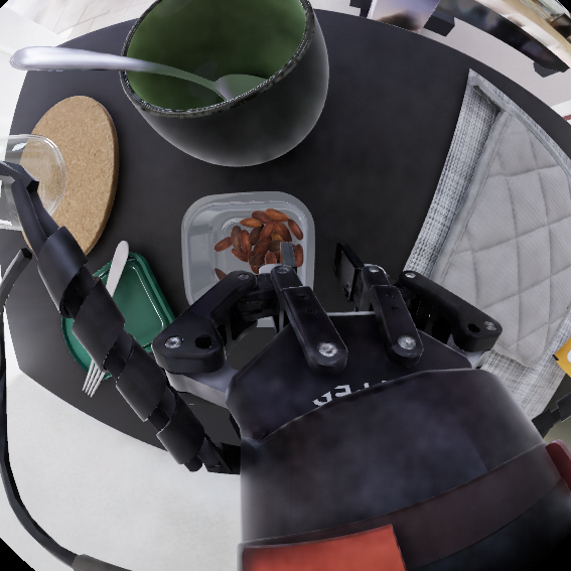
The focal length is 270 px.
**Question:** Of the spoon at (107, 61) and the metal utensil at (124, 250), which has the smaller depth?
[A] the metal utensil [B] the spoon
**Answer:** [B]

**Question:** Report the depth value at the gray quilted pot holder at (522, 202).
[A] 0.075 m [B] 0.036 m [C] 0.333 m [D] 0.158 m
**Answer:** [D]

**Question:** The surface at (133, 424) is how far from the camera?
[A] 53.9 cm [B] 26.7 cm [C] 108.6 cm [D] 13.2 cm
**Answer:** [B]

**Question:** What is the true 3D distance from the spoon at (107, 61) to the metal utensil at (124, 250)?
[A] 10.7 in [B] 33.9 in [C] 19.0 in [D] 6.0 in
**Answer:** [D]

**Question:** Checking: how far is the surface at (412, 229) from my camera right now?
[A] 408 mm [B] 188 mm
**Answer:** [B]

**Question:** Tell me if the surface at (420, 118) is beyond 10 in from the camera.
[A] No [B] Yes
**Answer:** [A]

